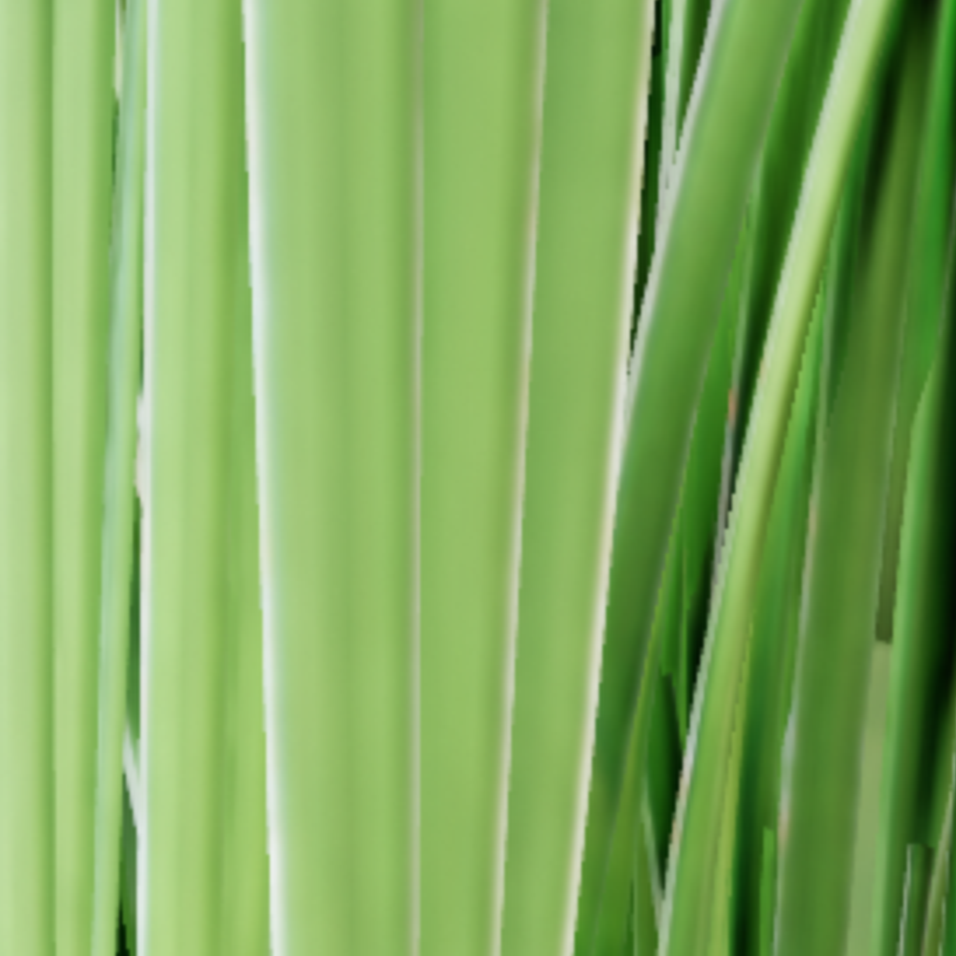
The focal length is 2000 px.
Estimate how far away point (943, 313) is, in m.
0.122
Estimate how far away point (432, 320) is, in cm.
7.0
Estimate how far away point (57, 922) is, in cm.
12.8
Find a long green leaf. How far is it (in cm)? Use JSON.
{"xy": [495, 376], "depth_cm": 7.0}
